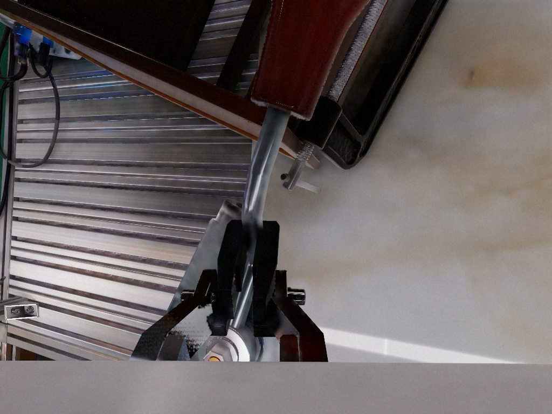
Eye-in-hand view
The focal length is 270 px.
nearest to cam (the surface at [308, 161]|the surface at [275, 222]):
the surface at [275, 222]
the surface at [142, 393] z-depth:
2.4 in
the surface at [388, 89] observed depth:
11.2 in
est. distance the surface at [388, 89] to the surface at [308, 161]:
4.5 in
